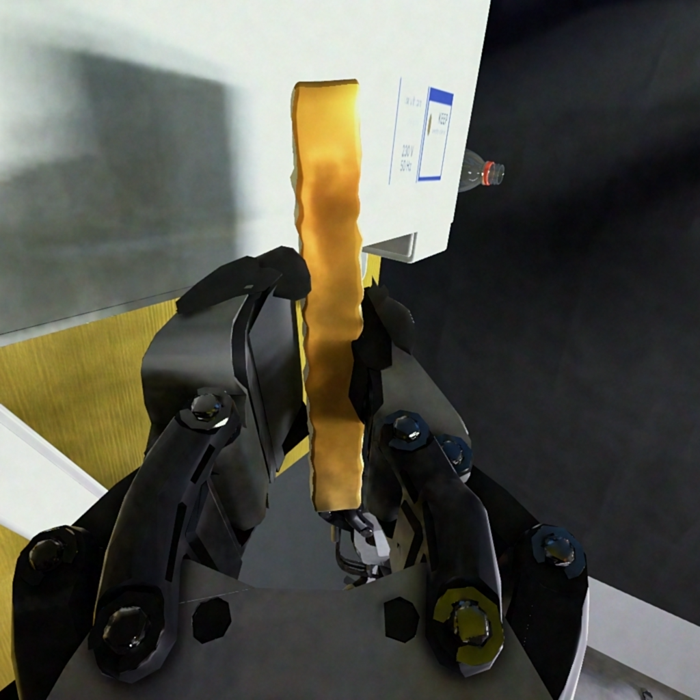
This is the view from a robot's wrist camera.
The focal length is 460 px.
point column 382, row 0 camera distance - 26.1 centimetres
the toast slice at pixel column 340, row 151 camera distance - 9.2 centimetres
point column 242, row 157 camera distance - 21.1 centimetres
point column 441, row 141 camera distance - 37.6 centimetres
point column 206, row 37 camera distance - 17.9 centimetres
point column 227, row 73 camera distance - 19.2 centimetres
